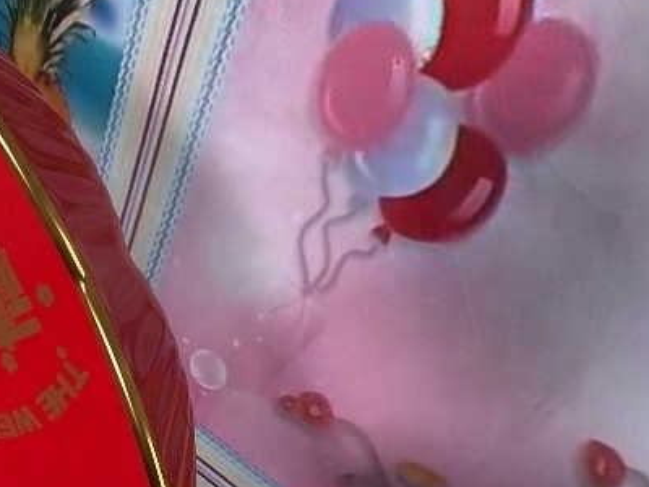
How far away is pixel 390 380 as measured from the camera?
13.5 cm

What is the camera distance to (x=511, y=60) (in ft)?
0.363

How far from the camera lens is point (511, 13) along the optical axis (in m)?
0.109

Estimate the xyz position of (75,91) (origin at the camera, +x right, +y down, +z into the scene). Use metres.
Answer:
(-0.055, -0.033, 0.146)

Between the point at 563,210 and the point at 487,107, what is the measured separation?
0.063 ft

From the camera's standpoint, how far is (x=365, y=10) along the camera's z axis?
117 millimetres

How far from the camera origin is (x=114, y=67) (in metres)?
0.139

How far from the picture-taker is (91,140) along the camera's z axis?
0.485 feet

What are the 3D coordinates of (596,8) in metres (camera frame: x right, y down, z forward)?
(0.035, -0.031, 0.105)

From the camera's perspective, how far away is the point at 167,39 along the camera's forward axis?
13.2 cm

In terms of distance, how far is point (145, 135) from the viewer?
5.57 inches

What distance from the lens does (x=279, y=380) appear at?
146mm

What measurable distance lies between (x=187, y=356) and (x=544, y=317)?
0.076 meters

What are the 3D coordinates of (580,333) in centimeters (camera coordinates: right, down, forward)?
(3.9, 1.5, 11.8)

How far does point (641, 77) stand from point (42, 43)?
0.112 meters

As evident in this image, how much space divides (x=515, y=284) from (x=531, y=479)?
0.036m
